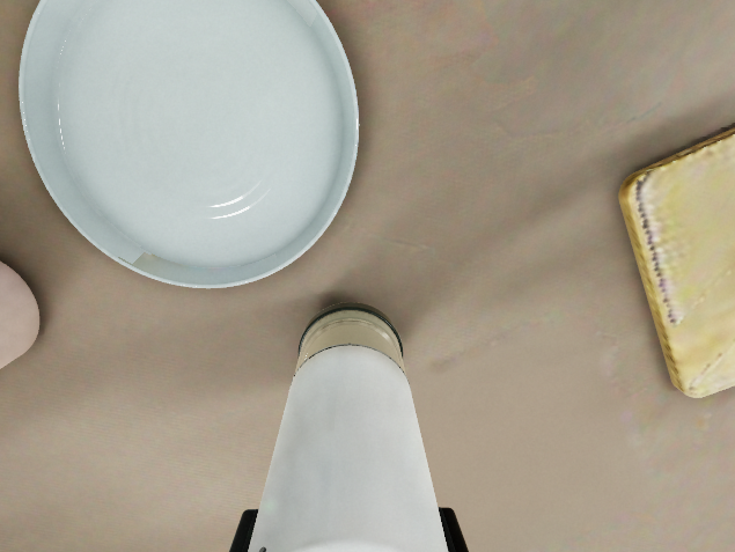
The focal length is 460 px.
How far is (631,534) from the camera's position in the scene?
36.3 cm

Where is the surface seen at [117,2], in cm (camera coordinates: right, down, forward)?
(-13.5, -14.7, 24.8)

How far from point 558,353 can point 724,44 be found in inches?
7.84

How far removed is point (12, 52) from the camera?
10.11 inches

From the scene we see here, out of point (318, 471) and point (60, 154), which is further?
point (60, 154)

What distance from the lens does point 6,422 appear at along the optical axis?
32.3 cm

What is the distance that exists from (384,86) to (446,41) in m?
0.041

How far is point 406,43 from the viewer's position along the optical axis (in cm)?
26.2

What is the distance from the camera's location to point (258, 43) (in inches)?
10.05

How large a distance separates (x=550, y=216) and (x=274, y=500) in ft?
0.777

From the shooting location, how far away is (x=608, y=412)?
1.088ft

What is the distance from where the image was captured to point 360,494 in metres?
0.123

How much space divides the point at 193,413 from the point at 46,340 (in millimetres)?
113

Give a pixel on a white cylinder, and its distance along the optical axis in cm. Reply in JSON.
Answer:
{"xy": [358, 486], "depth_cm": 12.6}

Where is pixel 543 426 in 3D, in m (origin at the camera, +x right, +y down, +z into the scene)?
(0.128, 0.110, 0.334)

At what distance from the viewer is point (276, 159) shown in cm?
27.2

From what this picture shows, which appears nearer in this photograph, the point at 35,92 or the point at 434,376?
the point at 35,92

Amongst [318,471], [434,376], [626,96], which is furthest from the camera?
[434,376]
